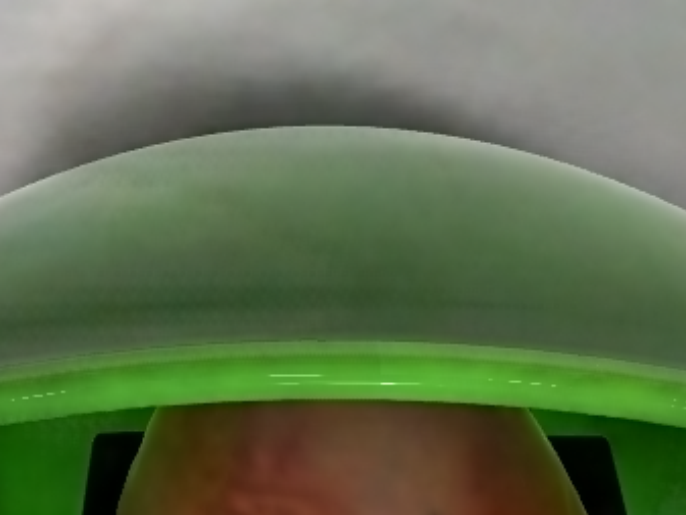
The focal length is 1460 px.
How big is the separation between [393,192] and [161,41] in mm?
49

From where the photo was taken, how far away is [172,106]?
144 mm

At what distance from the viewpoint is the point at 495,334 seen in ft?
0.252

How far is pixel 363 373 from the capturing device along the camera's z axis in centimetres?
7.2

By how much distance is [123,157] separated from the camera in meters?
0.119

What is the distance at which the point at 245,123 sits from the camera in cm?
14.6

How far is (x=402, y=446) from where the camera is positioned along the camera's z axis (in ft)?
0.370

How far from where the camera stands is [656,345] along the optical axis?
0.259 feet

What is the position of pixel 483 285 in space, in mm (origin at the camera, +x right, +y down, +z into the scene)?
(8, 2, 83)

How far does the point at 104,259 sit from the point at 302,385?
2.1cm

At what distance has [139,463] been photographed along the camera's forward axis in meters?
0.125

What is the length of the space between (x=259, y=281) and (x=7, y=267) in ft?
0.061

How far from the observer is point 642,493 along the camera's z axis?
0.178 metres

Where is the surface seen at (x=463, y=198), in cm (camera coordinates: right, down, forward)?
(0.8, -0.4, 9.8)

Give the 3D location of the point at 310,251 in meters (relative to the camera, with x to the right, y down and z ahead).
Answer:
(-0.002, 0.000, 0.086)
